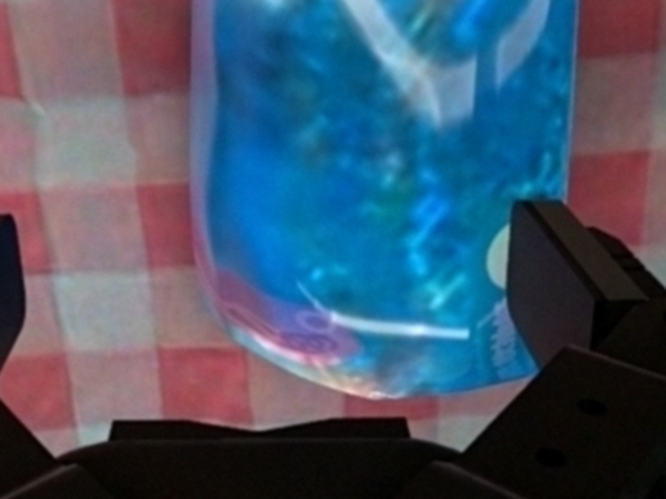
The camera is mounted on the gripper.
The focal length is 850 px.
For pointing at the point at (254, 324), the required shift in the wrist image is down.
Lining up the fingers on the point at (309, 31) means moving them 1 cm right and 3 cm up.
The gripper's remaining advance to be level with the blue plastic pack at (386, 163) is 5 cm.
